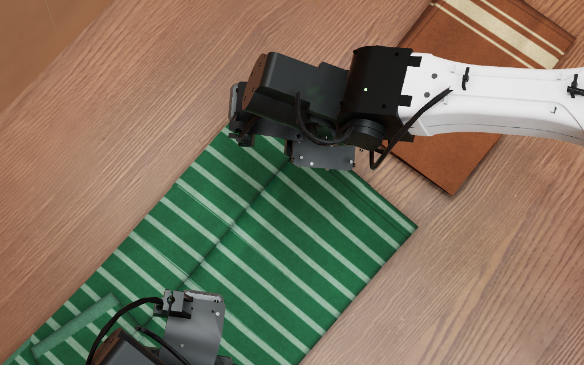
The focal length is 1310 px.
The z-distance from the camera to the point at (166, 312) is 1.19 metres.
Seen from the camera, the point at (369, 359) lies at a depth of 1.43 metres.
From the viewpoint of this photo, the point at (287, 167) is 1.49 metres away.
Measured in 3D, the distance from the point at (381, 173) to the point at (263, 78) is 0.34 metres.
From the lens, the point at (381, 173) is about 1.50 metres away.
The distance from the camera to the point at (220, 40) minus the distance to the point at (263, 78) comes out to 0.35 metres.
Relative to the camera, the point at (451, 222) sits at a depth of 1.48 metres.
